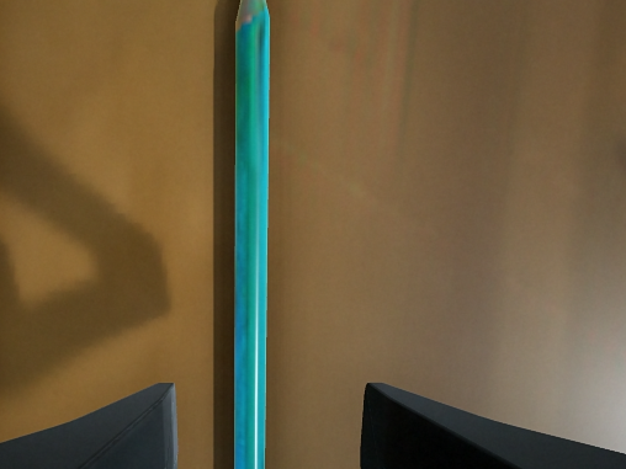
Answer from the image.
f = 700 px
Prompt: What's the straight-line gap from fingertip to the spot at [242, 352]? (in cm) Reply in plain English.
Response: The gap is 3.6 cm.

Prompt: What's the straight-line gap from fingertip to the teal writing utensil? (in cm) Reply in plain English.
Response: The gap is 3.7 cm.

Prompt: What's the straight-line gap from fingertip to the spot at [239, 187]? (in cm) Reply in plain English.
Response: The gap is 5.1 cm.

Prompt: What's the straight-line gap from fingertip to the spot at [245, 124]? (in cm) Reply in plain English.
Response: The gap is 6.0 cm.

